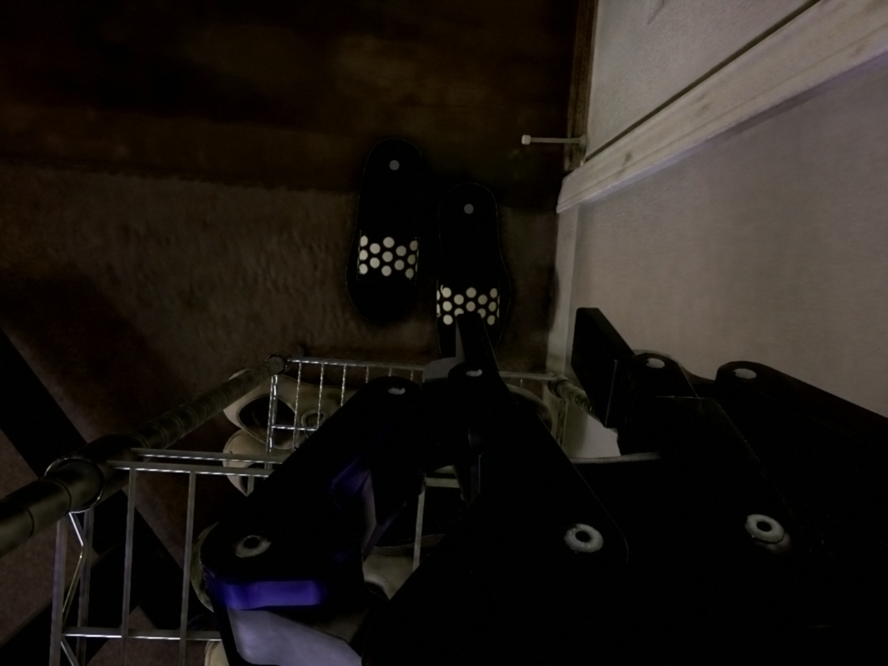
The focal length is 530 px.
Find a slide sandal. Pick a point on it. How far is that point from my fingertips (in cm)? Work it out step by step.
Where the fingertips would meet: at (524, 342), depth ≈ 17.2 cm
Slide sandal: at (377, 239), depth ≈ 79.1 cm
Forward = object depth - fingertip depth = 79.1 - 17.2 = 61.9 cm
Right of the fingertips ≈ -12.5 cm
Down from the fingertips ≈ -14.2 cm
Total distance = √(forward² + right² + down²) = √(61.9² + (-12.5)² + (-14.2)²) = 64.7 cm
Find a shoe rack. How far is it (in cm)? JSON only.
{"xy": [96, 478], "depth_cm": 26.7}
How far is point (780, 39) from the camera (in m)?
0.373
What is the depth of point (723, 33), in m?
0.468
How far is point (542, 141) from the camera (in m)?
0.800
